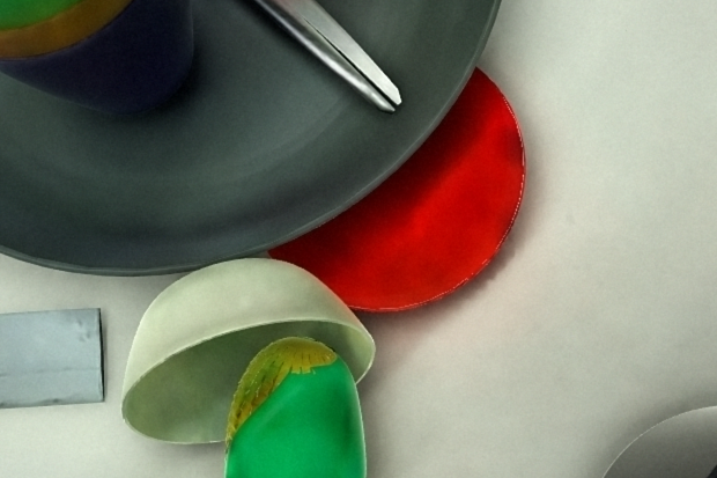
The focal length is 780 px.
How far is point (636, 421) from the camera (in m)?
0.271
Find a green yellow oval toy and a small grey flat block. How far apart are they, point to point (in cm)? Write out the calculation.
Green yellow oval toy: at (294, 434), depth ≈ 23.5 cm
Small grey flat block: at (45, 343), depth ≈ 29.1 cm
Difference in the image plane ≈ 9.6 cm
Depth difference = 29.1 − 23.5 = 5.6 cm
Total distance = √(difference in the image plane² + depth difference²) = √(9.6² + 5.6²) = 11.1 cm
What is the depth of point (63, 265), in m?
0.248
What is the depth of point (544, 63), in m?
0.294
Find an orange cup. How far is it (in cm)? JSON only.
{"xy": [86, 8], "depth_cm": 19.6}
